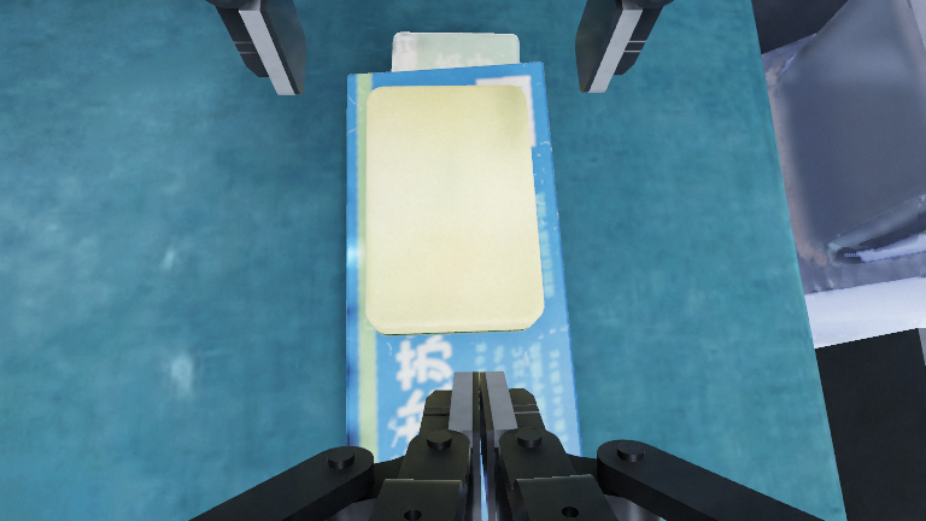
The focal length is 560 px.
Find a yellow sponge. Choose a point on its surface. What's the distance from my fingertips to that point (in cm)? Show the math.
Where the fingertips would meet: pixel (480, 416), depth ≈ 14.7 cm
Yellow sponge: pixel (434, 253), depth ≈ 23.1 cm
Forward = object depth - fingertip depth = 23.1 - 14.7 = 8.4 cm
Right of the fingertips ≈ -1.6 cm
Down from the fingertips ≈ -4.4 cm
Straight-line distance = √(forward² + right² + down²) = √(8.4² + (-1.6)² + (-4.4)²) = 9.6 cm
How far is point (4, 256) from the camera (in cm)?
32.6
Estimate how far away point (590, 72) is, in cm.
16.2
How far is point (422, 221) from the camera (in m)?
0.234
